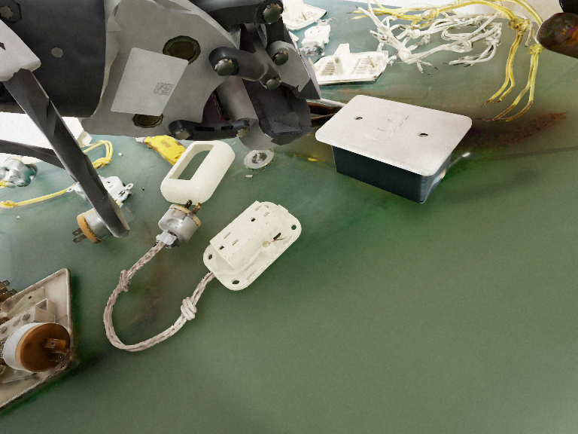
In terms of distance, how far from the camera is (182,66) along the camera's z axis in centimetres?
11.8

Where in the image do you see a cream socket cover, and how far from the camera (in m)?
[204,181], 0.354 m

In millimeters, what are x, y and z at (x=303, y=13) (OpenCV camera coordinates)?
(29, -403, 626)

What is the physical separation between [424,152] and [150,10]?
0.211 metres

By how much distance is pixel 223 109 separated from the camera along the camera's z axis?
0.171 meters

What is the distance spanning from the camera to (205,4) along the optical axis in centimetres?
10.8

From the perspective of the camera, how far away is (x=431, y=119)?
26.9 centimetres

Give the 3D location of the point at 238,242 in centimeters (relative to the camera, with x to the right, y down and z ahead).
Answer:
(-4.4, 2.3, 27.4)

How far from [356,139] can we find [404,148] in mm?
42

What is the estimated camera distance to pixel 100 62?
0.096 m

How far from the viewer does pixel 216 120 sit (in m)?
0.159

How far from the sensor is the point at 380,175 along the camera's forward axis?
290 millimetres

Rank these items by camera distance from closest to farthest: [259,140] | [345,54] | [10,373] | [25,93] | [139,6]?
1. [25,93]
2. [139,6]
3. [259,140]
4. [10,373]
5. [345,54]

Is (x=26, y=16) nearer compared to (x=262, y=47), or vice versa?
(x=26, y=16)

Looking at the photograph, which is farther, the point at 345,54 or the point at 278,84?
the point at 345,54

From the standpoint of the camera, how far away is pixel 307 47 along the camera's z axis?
50.6cm

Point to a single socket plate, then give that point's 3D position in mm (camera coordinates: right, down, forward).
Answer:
(361, 150), at (61, -56, 267)

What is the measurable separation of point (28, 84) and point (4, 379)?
32.6cm

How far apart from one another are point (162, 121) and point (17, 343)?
231mm
